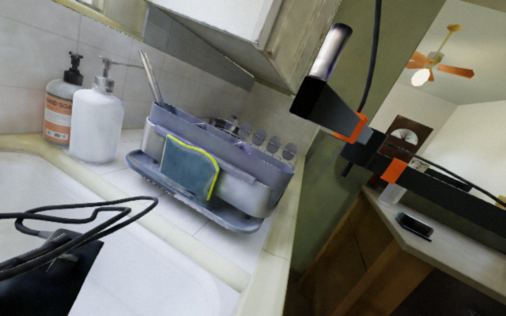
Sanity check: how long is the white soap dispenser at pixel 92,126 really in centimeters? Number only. 14.2
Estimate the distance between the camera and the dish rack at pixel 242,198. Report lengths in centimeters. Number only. 32.9
